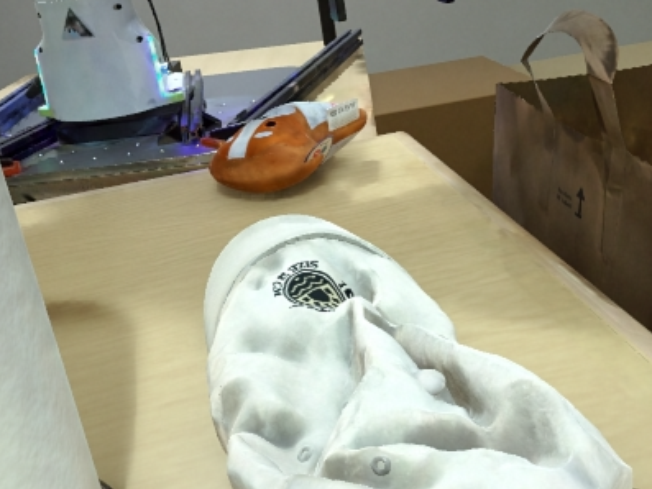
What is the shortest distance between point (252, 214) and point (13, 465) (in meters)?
0.39

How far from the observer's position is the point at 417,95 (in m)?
2.04

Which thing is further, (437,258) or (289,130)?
(289,130)

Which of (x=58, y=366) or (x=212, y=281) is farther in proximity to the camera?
(x=212, y=281)

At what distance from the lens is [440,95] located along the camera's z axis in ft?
6.58

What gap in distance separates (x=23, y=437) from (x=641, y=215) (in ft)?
1.16

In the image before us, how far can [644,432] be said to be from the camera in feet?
1.00

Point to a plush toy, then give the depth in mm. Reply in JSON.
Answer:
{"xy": [288, 127], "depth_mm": 624}

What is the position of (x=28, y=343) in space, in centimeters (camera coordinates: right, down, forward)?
(-9.0, 3.0, 23.7)

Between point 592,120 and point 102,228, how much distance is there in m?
0.43

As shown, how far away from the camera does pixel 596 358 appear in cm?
35.6

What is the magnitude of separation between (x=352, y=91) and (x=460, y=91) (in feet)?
3.21

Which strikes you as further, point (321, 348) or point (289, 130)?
point (289, 130)

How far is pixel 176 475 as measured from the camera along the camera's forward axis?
0.33 metres

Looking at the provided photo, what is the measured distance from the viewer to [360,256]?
38.4 centimetres

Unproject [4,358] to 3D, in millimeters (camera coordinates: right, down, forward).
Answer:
(-92, 33, 225)

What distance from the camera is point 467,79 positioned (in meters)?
2.14

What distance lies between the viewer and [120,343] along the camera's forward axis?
0.45 m
